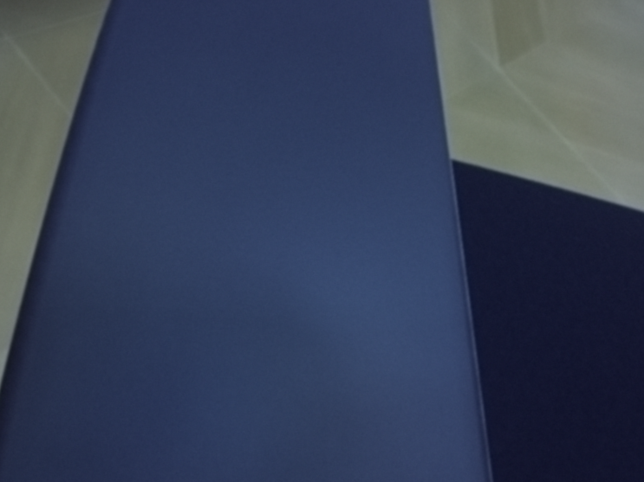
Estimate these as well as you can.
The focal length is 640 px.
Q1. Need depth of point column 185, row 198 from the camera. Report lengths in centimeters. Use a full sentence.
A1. The distance between the lens and point column 185, row 198 is 10.3 cm.

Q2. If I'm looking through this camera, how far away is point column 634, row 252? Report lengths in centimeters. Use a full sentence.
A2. Along the camera's viewing axis, point column 634, row 252 is 43.5 cm out.

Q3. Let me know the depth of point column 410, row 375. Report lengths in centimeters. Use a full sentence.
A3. The distance between the lens and point column 410, row 375 is 10.2 cm.

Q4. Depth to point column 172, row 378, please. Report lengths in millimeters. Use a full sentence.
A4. Relative to the camera, point column 172, row 378 sits at a depth of 88 mm.

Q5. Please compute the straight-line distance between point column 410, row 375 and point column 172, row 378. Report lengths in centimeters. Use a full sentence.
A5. Going straight from point column 410, row 375 to point column 172, row 378 covers 3.8 cm.

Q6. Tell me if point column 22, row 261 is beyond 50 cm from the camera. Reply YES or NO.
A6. YES

